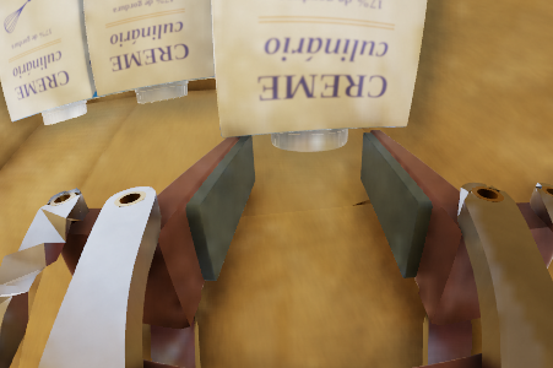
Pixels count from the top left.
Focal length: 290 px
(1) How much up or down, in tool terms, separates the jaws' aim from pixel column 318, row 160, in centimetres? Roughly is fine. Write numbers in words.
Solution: Down: one centimetre
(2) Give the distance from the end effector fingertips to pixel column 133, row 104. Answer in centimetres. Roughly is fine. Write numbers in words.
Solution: Seventeen centimetres
